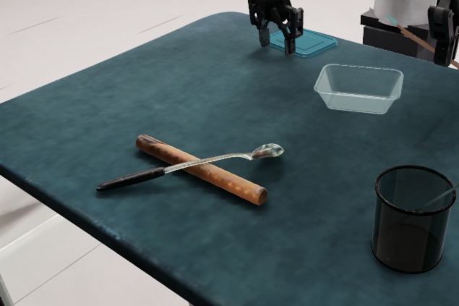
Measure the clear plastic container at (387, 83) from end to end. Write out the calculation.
Actual size ≈ 14.4 cm
Opposite edges: (315, 84), (401, 92)
Size in pixels = sqrt((401 - 315)^2 + (92 - 84)^2) = 86 px
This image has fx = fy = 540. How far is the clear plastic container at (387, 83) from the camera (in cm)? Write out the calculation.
Distance from the camera = focal length * actual size / size in pixels = 540 * 14.4 / 86 = 90.4 cm
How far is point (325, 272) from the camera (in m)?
0.625
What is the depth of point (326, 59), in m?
1.112
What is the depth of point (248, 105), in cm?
96.0
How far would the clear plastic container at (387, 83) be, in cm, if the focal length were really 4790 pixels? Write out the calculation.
Distance from the camera = focal length * actual size / size in pixels = 4790 * 14.4 / 86 = 802.0 cm
